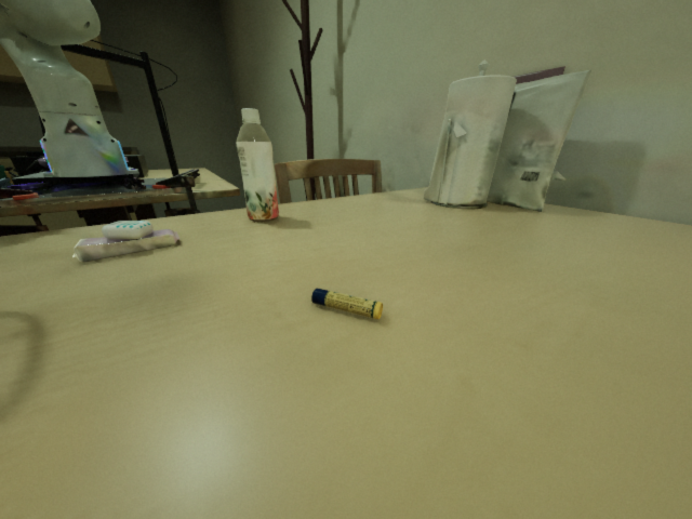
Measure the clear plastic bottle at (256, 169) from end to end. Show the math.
Actual size ≈ 18.3 cm
Edge pixels: (251, 123), (262, 221)
Apparent size = sqrt((262 - 251)^2 + (221 - 123)^2) = 99 px
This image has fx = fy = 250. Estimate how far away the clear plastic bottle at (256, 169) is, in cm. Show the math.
Distance from the camera = focal length * actual size / apparent size = 250 * 18.3 / 99 = 46.2 cm
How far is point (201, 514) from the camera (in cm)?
10.8
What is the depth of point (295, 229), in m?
0.481
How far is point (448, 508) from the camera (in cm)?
11.0
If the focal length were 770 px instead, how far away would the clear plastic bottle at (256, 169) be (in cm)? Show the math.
Distance from the camera = focal length * actual size / apparent size = 770 * 18.3 / 99 = 142.3 cm
